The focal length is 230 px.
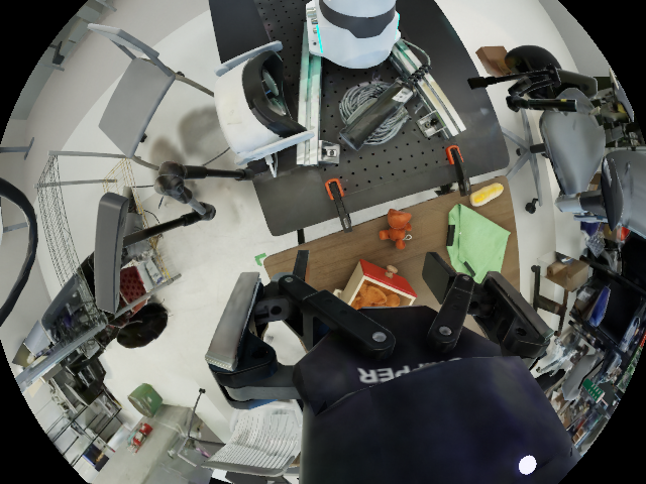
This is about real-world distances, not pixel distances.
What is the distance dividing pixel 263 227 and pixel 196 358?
124.1 cm

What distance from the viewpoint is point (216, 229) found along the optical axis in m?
1.257

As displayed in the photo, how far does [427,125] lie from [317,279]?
405 mm

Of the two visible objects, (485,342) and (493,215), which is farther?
(493,215)

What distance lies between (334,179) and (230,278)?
1.105 m

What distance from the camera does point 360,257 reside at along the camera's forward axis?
497mm

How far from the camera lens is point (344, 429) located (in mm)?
37

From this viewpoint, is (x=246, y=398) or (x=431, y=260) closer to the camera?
(x=246, y=398)

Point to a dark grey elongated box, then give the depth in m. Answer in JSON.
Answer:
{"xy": [377, 115], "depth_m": 0.364}

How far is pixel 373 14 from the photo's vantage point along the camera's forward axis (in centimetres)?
20.4

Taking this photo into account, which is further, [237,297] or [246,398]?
[237,297]

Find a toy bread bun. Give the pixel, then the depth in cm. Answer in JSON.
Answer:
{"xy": [483, 194], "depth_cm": 42.4}

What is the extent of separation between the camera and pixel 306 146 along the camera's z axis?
409 millimetres

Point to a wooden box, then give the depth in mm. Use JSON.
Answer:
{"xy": [402, 284], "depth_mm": 430}

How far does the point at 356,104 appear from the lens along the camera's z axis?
0.396m

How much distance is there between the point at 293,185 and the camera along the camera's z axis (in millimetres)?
465

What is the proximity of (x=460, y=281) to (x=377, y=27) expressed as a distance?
364 mm

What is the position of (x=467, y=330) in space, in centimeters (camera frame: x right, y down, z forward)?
(6.2, 3.8, 8.0)

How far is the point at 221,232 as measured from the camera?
4.128ft

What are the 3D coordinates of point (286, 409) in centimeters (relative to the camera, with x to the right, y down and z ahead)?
(-17.4, 79.4, 89.0)

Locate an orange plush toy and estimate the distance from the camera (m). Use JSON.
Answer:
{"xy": [398, 229], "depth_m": 0.448}

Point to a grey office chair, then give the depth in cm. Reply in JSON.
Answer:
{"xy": [562, 144], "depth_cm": 52.7}
